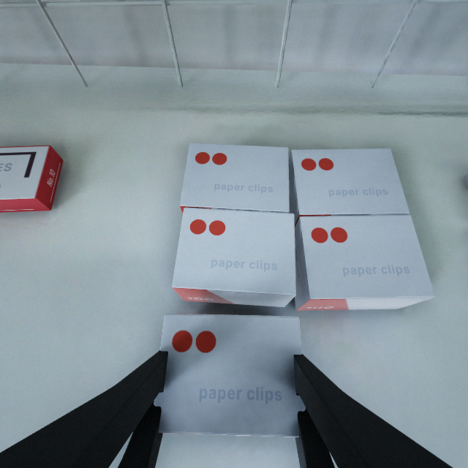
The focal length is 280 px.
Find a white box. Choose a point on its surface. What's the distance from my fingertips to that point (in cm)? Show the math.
Where the fingertips would meet: pixel (230, 361), depth ≈ 10.9 cm
White box: pixel (243, 352), depth ≈ 10.0 cm
Ahead = object depth − fingertip depth = 10.0 − 10.9 = -0.9 cm
Right of the fingertips ≈ 0.4 cm
Down from the fingertips ≈ -0.7 cm
Total distance = √(ahead² + right² + down²) = √((-0.9)² + 0.4² + (-0.7)²) = 1.2 cm
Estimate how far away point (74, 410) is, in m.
0.063
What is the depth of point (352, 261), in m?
0.119
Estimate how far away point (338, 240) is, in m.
0.123
